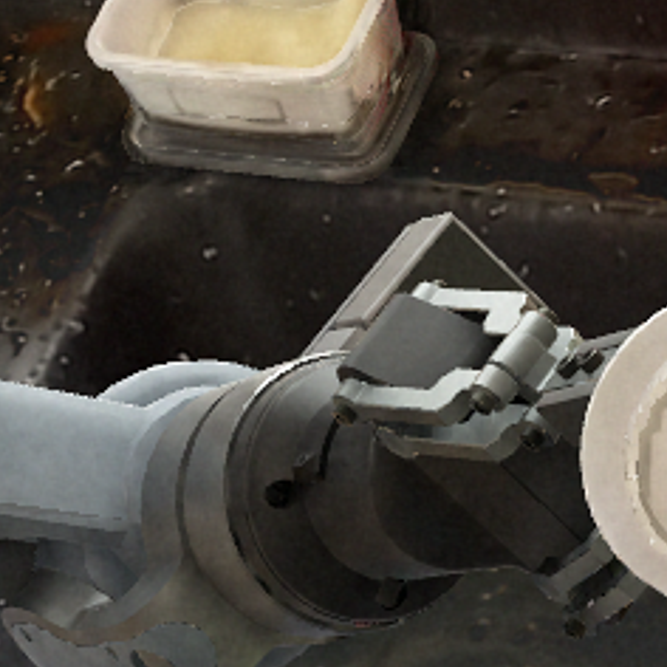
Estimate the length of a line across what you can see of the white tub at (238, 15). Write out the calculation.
Real span ≈ 11.9 cm
Edges: (96, 21), (403, 49)
Span in pixels = √((403 − 96)² + (49 − 21)²) = 308 px
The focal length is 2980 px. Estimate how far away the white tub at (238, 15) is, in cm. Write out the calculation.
Distance from the camera = focal length × real span ÷ span in pixels = 2980 × 11.9 ÷ 308 = 115.1 cm
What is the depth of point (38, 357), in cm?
113.1
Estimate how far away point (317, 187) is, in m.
1.16
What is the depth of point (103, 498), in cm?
81.8
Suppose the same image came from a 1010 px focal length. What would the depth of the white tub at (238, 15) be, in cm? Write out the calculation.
Distance from the camera = focal length × real span ÷ span in pixels = 1010 × 11.9 ÷ 308 = 39.0 cm
